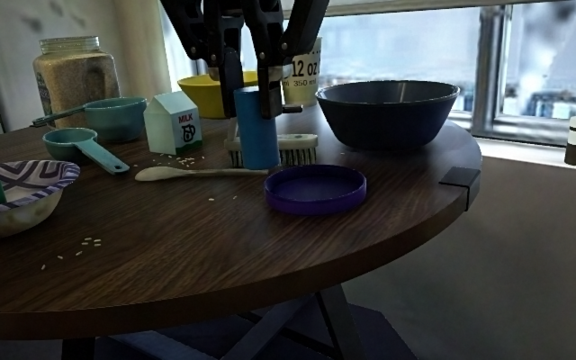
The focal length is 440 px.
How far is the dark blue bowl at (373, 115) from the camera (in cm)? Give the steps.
Real size ≈ 14.2 cm
Edge pixels: (324, 116), (447, 116)
Apparent size = 447 − 324 = 123 px
Depth = focal length × real size / apparent size = 440 × 14.2 / 123 = 50.8 cm
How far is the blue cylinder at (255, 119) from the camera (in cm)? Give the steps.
Real size ≈ 6.3 cm
Edge pixels: (251, 86), (263, 169)
Apparent size = √((263 − 251)² + (169 − 86)²) = 84 px
Depth = focal length × real size / apparent size = 440 × 6.3 / 84 = 33.0 cm
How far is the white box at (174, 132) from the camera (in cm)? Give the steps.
Real size ≈ 8.1 cm
Edge pixels: (167, 93), (178, 154)
Apparent size = √((178 − 167)² + (154 − 93)²) = 62 px
Depth = focal length × real size / apparent size = 440 × 8.1 / 62 = 57.5 cm
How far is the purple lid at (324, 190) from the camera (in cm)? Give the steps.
Real size ≈ 9.0 cm
Edge pixels: (264, 190), (366, 190)
Apparent size = 366 − 264 = 102 px
Depth = focal length × real size / apparent size = 440 × 9.0 / 102 = 38.8 cm
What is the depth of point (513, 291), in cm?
115.8
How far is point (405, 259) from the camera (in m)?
1.363
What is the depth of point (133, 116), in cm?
63.9
